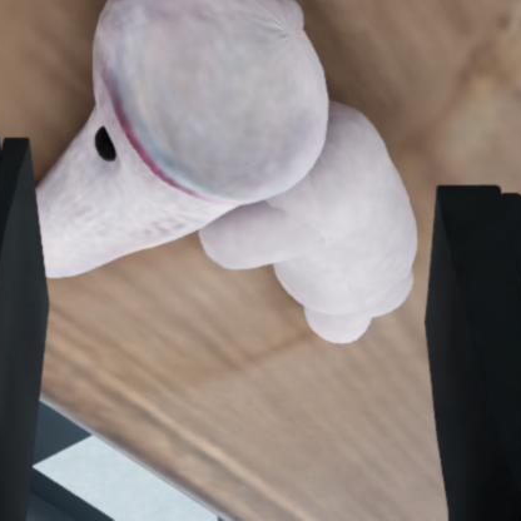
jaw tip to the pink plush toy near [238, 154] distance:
0.014 meters.
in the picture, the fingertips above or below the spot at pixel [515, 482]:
Above.
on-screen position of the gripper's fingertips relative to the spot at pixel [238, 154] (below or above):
Below.
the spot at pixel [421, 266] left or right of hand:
Right.
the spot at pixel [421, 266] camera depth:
0.191 meters.
